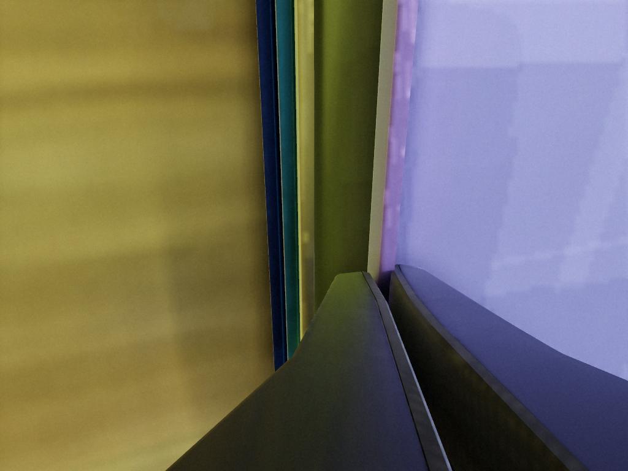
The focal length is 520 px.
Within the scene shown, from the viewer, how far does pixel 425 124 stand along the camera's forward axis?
75 millimetres

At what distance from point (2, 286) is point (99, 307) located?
0.74 inches

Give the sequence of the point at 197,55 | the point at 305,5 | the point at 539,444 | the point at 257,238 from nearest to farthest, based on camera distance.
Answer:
the point at 539,444 < the point at 305,5 < the point at 197,55 < the point at 257,238

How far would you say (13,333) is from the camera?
0.352 feet

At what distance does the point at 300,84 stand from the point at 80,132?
0.047 meters

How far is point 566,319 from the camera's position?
0.353ft

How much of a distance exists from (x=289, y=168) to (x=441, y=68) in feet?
0.096

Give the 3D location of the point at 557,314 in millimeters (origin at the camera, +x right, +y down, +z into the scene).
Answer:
(50, 16, 106)

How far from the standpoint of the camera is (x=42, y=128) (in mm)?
92

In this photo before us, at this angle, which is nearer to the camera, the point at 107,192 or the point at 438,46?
the point at 438,46

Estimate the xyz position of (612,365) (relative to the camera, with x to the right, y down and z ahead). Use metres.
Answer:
(0.071, 0.031, 0.122)

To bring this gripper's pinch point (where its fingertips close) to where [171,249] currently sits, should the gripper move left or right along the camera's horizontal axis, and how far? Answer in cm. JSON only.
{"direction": "left", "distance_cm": 4.0}

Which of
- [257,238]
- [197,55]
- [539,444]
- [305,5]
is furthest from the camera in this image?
[257,238]

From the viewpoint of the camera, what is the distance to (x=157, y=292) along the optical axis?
11.5 cm

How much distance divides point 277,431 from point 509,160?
0.224 feet

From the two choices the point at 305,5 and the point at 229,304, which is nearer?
the point at 305,5

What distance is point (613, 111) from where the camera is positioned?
0.086 metres

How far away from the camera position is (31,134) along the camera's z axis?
0.091 meters

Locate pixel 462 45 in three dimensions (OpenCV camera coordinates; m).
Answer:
(0.020, -0.026, 0.071)

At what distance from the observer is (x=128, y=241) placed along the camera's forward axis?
0.352ft

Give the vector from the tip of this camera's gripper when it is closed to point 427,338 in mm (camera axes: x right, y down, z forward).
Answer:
(1, 0, -29)

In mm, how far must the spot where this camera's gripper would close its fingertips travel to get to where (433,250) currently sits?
17

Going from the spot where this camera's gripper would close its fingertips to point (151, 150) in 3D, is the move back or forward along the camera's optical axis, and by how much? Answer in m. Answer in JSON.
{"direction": "forward", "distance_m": 0.024}

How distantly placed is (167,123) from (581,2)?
0.237ft

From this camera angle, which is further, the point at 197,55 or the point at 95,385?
the point at 95,385

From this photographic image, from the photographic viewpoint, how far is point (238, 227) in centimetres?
11.5
